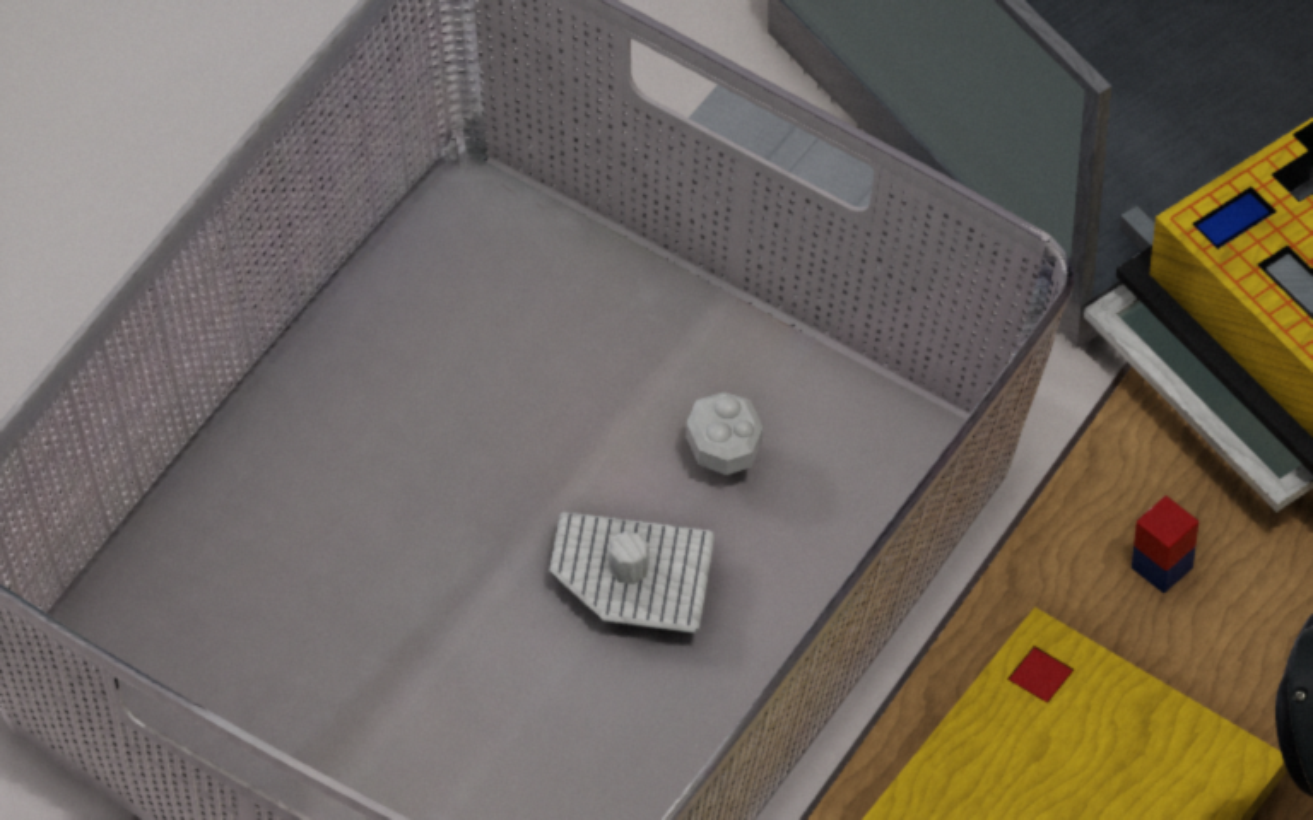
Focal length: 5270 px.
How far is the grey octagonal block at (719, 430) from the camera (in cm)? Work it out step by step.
Physical span: about 2.9 cm
Edge pixels: (687, 418), (760, 446)
Apparent span = sqrt((760 - 687)^2 + (446 - 418)^2) = 78 px
Distance = focal length * physical span / apparent span = 5270 * 2.9 / 78 = 195.9 cm
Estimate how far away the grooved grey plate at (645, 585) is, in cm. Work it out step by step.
Physical span: about 5.8 cm
Edge pixels: (550, 562), (707, 582)
Apparent span = sqrt((707 - 550)^2 + (582 - 562)^2) = 158 px
Distance = focal length * physical span / apparent span = 5270 * 5.8 / 158 = 193.5 cm
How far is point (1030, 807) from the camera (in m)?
1.889
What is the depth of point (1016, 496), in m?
1.980
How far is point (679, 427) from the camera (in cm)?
199.1
